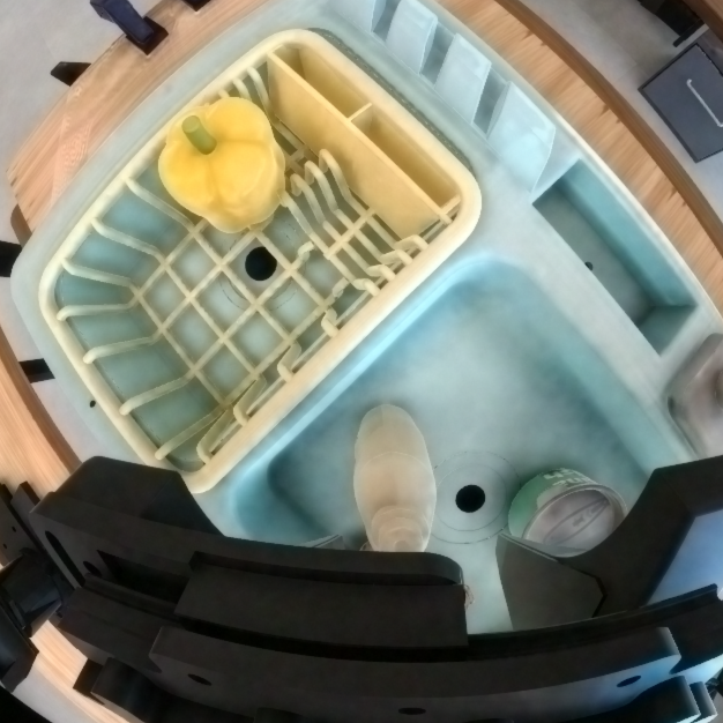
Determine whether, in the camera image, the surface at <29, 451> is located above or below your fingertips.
above
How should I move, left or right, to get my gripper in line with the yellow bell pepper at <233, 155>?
left
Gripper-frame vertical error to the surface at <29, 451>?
5.5 cm down
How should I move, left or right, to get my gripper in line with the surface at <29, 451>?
left
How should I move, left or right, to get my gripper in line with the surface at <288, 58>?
left
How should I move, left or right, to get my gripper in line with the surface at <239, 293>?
left
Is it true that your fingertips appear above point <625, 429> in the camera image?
no
